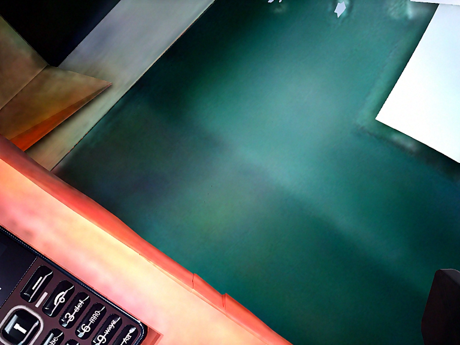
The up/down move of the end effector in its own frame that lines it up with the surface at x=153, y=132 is 7.4 centimetres down.
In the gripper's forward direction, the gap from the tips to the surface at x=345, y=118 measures 21.1 centimetres.
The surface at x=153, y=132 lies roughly 22.4 centimetres from the fingertips.
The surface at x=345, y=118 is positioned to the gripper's right.
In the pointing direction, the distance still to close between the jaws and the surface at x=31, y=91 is 19.0 centimetres.
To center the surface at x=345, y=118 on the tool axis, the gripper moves 7.2 centimetres to the right and 6.7 centimetres down.
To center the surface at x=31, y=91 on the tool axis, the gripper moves 10.3 centimetres to the left and 4.1 centimetres down.
